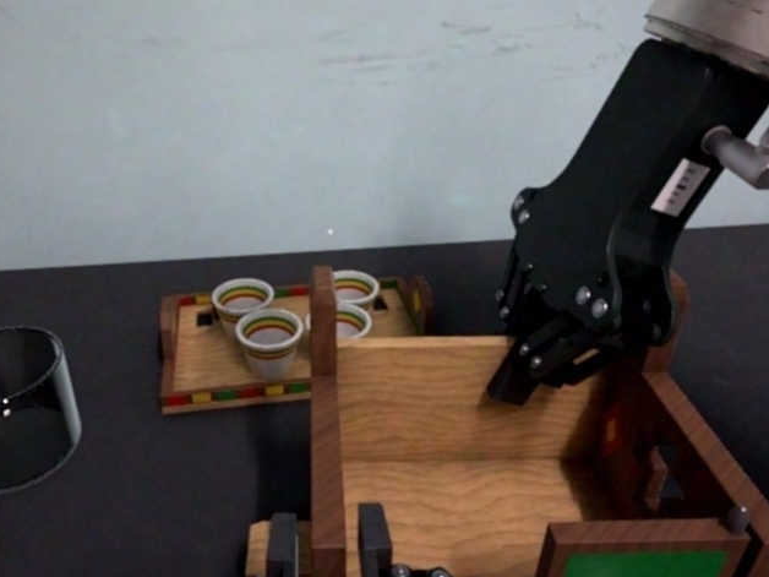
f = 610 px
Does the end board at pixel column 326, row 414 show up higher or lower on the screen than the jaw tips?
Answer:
higher
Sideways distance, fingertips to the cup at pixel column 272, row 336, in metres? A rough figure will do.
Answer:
left 0.03
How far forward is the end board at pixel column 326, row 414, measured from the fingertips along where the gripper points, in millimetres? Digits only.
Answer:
33
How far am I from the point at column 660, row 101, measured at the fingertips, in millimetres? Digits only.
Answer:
172
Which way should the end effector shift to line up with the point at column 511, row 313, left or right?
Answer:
right
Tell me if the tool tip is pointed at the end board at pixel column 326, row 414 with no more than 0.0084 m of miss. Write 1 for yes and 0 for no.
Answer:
0
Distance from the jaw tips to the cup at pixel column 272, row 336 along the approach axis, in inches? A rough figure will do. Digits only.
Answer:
8
